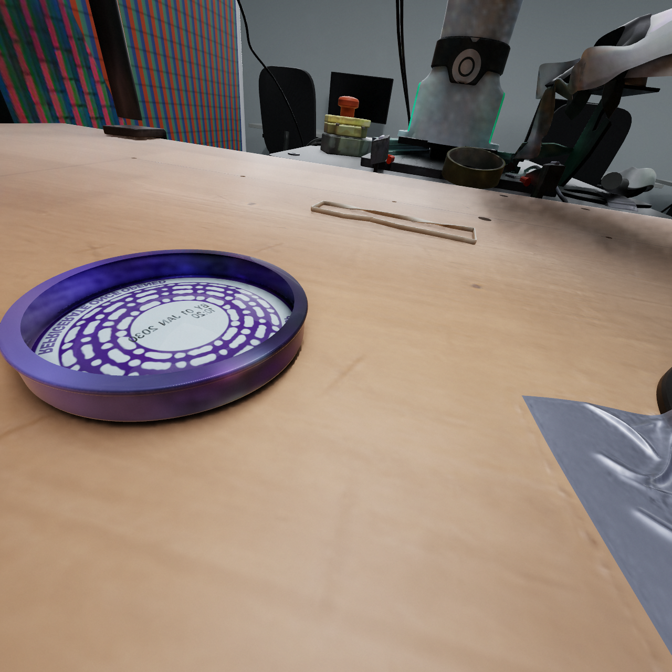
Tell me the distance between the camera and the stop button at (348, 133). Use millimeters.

584 mm

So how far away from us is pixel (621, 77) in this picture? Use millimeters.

402 mm

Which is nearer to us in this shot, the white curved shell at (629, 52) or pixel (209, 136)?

the white curved shell at (629, 52)

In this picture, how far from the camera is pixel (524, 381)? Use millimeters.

85 mm

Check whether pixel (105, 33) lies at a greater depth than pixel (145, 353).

yes

